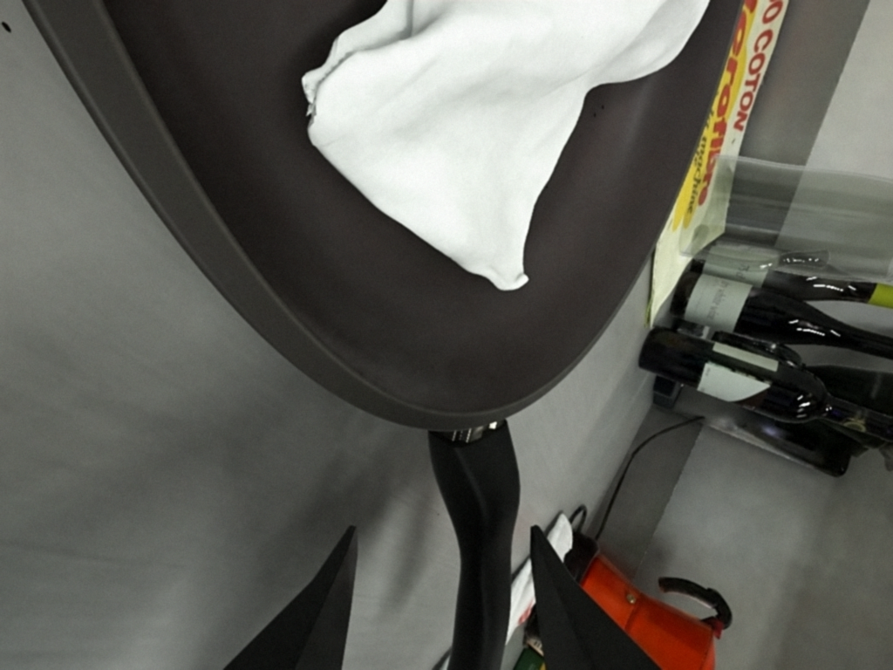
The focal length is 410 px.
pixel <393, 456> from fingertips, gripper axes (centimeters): left by 2.7; up by 0.0; forward by 6.9
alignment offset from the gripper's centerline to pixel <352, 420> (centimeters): left by 4.1; up by 3.1
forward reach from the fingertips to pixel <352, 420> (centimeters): 3.9
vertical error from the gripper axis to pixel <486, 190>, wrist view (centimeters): up by 12.9
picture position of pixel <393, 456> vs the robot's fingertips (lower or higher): higher
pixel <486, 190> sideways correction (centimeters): right by 1.6
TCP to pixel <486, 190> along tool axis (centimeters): 3.0
